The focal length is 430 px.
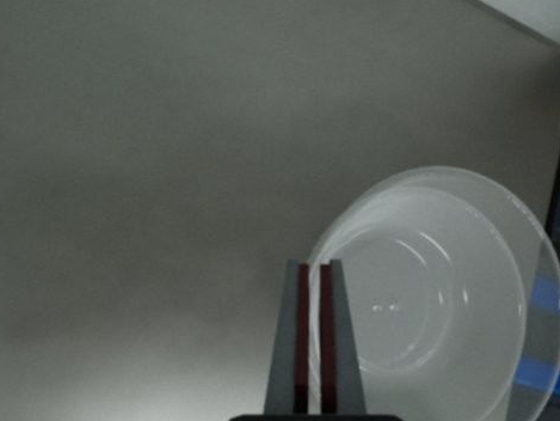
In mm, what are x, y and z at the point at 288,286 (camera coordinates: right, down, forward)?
(2, 21, 121)

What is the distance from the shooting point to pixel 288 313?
11.2 cm

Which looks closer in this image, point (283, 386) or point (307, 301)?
point (283, 386)

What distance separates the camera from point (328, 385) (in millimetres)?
96

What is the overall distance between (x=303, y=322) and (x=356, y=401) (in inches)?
1.00

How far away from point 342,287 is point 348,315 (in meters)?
0.010

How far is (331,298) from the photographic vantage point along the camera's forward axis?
0.384ft

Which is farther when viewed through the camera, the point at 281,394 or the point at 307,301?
the point at 307,301

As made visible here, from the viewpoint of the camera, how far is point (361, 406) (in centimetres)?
9.0

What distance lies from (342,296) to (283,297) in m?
0.016

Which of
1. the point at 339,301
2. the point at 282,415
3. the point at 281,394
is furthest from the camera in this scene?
the point at 339,301

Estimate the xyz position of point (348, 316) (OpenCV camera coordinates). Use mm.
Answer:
(18, 28, 110)

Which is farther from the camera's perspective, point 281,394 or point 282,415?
point 281,394

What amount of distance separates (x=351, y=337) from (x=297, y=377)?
0.017 m

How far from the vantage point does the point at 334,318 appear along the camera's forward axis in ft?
0.361

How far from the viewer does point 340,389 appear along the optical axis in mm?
93

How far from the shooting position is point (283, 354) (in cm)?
10.2

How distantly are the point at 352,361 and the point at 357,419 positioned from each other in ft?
0.158

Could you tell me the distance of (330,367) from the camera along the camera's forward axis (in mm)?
99

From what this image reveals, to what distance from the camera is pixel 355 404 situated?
9.0 cm

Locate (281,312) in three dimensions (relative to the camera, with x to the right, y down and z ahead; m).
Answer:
(0.000, 0.027, 0.113)

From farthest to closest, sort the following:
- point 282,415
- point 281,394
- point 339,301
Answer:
point 339,301, point 281,394, point 282,415
